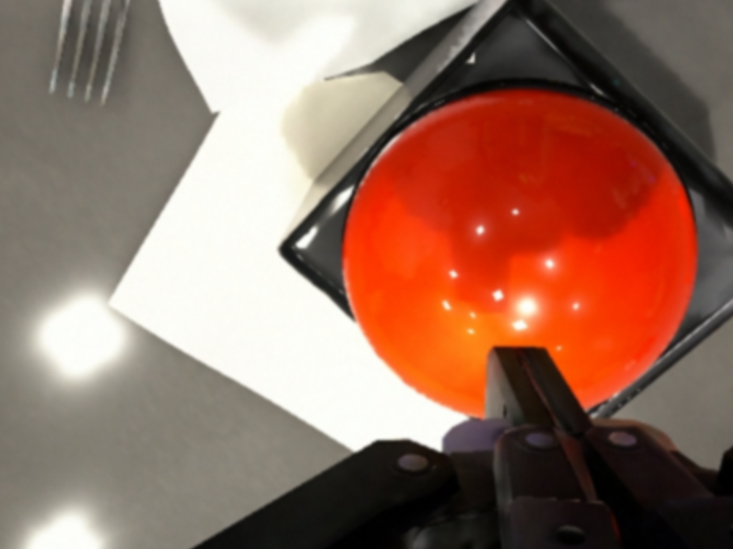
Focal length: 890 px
Which is closer to the gripper's fingertips, the spot at (257, 102) or the push button case seen at (528, 243)?
Answer: The push button case seen at (528, 243)
what's the in-plane offset to the spot at (420, 437) from the tool tip's line
(in inches) No need to be exact.
Answer: Left 0 inches, down 4 inches
What forward distance along the tool axis separates the fingertips from the spot at (420, 437)? (in inches) No need to be exact.
Answer: 6 inches
